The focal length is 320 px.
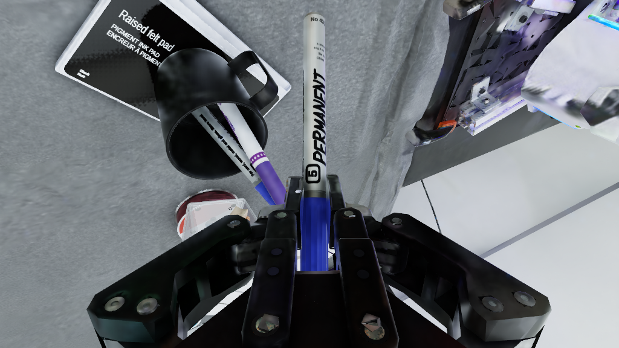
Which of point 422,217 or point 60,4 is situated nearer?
point 60,4

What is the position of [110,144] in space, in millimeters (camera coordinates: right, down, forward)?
(-222, -33, 355)

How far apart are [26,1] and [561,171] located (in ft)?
5.366

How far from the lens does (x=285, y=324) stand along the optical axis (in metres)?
0.080

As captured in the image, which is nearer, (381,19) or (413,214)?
(381,19)

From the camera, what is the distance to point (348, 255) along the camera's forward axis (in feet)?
0.334

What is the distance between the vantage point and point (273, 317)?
0.080 meters

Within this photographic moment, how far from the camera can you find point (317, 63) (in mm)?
189

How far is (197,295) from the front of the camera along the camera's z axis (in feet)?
0.375

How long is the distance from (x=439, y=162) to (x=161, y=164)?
57.4 cm

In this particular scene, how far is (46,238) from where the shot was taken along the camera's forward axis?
0.406 meters

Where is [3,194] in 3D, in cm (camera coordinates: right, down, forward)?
(-32.8, 2.2, 34.1)

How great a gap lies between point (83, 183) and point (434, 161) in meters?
0.633

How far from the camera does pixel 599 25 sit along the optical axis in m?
0.418

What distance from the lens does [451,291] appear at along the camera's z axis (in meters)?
0.118

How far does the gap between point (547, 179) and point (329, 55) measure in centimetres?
129.0

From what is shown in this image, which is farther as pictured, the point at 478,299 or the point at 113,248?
the point at 113,248
